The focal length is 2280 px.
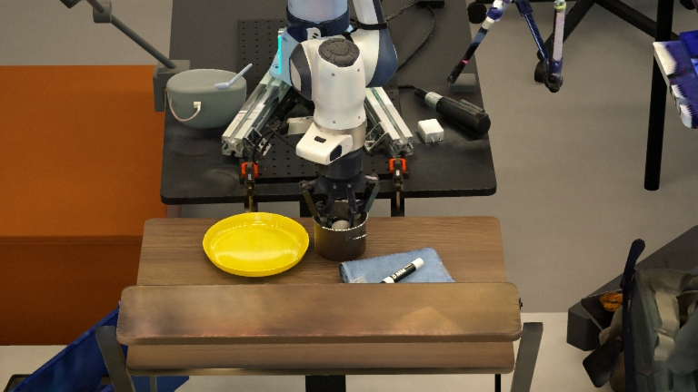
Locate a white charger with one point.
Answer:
[433, 127]

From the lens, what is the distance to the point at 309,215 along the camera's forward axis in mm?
4165

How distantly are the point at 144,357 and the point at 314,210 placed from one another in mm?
412

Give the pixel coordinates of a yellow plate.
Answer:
[230, 246]

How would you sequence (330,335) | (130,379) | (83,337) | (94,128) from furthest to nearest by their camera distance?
(94,128)
(83,337)
(130,379)
(330,335)

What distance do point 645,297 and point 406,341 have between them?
950 mm

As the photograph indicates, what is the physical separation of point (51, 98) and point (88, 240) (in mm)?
586

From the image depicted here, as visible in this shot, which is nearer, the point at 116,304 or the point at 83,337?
the point at 83,337

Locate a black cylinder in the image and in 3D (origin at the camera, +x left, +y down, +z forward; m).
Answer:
(461,116), at (-0.208, -0.147, 4.210)

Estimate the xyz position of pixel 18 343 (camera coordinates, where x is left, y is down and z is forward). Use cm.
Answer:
(70.9, 31.7, 488.2)

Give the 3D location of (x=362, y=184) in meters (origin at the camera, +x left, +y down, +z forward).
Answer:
(-0.024, -0.020, 4.072)

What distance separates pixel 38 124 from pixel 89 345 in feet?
3.19

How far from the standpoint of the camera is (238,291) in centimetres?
361.9

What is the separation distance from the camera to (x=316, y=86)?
148.04 inches

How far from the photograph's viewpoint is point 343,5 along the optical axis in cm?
419.4

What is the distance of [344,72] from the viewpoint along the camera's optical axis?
3.73m

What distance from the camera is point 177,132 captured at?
423.3 cm

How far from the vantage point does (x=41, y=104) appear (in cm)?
517.8

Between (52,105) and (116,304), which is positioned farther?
(52,105)

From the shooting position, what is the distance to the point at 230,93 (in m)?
4.18
